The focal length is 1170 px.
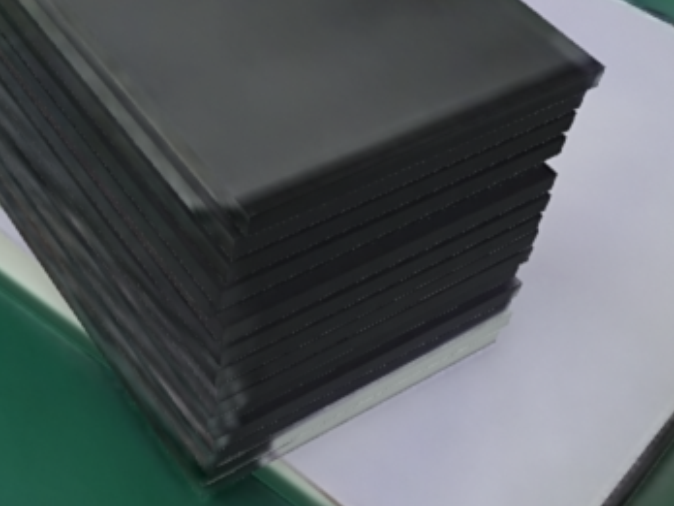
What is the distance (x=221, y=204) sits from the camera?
16.88 inches

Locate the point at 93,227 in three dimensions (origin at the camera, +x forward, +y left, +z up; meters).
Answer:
(0.530, 0.112, 0.012)

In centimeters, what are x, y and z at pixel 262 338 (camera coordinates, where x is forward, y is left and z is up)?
(47.2, 3.0, -3.4)

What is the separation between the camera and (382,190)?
464mm

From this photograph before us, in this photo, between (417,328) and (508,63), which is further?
(417,328)

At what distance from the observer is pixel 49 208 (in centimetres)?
56.5

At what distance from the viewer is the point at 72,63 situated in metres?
0.49

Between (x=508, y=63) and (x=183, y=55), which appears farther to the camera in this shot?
(x=508, y=63)

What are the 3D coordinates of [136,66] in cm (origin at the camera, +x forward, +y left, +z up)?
(46.0, 8.0, 7.4)

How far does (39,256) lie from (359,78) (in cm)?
21.9

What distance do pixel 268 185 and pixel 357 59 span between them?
87mm

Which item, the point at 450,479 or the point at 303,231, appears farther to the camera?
the point at 450,479

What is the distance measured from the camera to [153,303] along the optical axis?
0.49 metres

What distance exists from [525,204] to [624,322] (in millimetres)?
137

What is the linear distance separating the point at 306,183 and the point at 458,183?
8.9 centimetres

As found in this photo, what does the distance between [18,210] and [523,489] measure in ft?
0.97

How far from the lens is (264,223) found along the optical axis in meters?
0.42

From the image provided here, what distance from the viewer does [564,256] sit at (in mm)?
676

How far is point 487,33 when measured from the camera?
0.51 meters

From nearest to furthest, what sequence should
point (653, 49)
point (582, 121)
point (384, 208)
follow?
point (384, 208) → point (582, 121) → point (653, 49)

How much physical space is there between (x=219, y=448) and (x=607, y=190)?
0.32 m

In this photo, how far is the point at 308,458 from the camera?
0.56 meters

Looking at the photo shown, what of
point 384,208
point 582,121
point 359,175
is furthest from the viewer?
point 582,121
